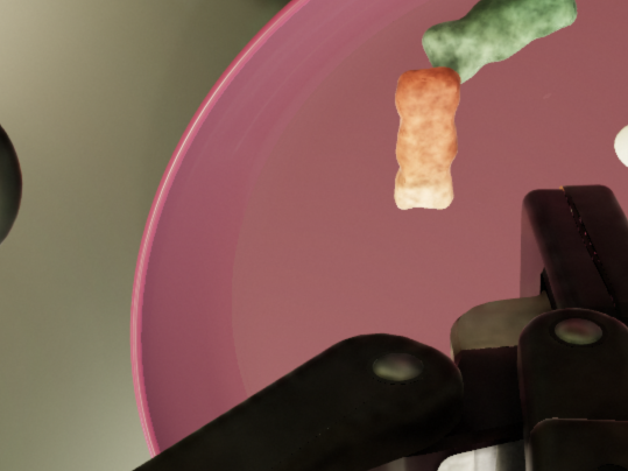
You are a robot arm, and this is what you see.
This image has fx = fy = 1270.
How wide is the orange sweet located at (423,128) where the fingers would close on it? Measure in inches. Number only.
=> 0.5
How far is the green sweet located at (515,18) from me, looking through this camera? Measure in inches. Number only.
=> 9.5
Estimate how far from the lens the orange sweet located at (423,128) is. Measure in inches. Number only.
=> 9.6
